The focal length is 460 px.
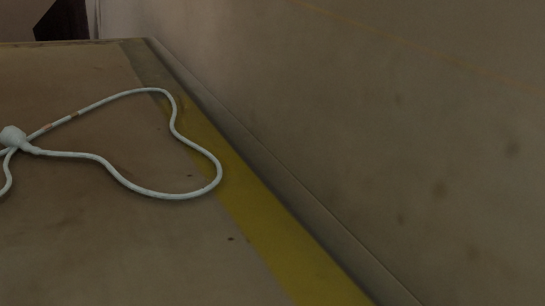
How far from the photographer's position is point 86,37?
1.410 m

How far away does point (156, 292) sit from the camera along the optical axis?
0.873ft

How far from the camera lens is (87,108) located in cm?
48.6

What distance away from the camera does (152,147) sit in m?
0.426

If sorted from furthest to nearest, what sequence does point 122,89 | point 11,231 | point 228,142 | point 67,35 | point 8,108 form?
point 67,35 → point 122,89 → point 8,108 → point 228,142 → point 11,231

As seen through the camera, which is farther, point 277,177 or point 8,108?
point 8,108

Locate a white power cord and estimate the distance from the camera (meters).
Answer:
[13, 132], 0.395 meters

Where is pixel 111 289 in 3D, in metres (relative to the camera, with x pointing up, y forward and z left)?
(-0.078, 0.266, 0.092)

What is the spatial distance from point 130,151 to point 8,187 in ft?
0.358

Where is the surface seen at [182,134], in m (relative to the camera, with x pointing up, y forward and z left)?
(0.018, 0.455, 0.088)

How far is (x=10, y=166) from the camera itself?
0.380 metres

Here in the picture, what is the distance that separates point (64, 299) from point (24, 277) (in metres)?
0.033

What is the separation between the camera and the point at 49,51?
673 mm

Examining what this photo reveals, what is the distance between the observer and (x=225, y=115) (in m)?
0.506

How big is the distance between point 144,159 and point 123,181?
5.1cm

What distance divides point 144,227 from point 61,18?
129.7 cm

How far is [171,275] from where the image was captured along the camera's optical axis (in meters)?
0.280

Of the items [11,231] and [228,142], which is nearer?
[11,231]
